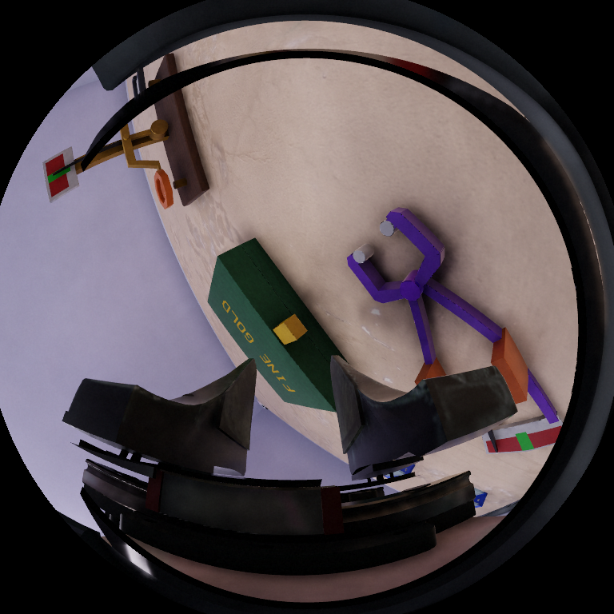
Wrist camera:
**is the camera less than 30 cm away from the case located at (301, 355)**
yep

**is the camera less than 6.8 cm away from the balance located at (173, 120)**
nope

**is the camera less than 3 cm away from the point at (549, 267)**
nope

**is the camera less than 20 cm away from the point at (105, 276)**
nope

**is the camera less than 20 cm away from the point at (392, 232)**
yep

